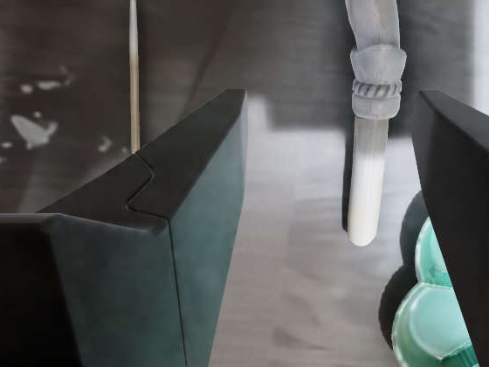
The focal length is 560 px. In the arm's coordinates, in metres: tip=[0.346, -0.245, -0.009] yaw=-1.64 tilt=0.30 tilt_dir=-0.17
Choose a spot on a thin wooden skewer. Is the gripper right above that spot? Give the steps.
Thin wooden skewer: pixel (134, 17)
Spot straight below the gripper: (305, 66)
Offset right in the image ~ -0.055 m
Offset up in the image ~ 0.016 m
Image right, in the arm's axes = (cos(yaw), sin(yaw)) = (cos(-1.64), sin(-1.64)) = (-0.069, -0.998)
Image up, in the arm's axes = (-sin(yaw), cos(yaw)) = (0.998, -0.069)
Move = offset right * image right + offset up * image up = -0.055 * (-0.069, -0.998) + 0.016 * (0.998, -0.069) = (0.020, 0.054) m
New position = tip + move = (0.346, -0.245) + (0.020, 0.054) = (0.366, -0.191) m
Length of the move = sqrt(0.020**2 + 0.054**2) = 0.058 m
Lined up (within 0.02 m)? 0.058 >= 0.02, so no
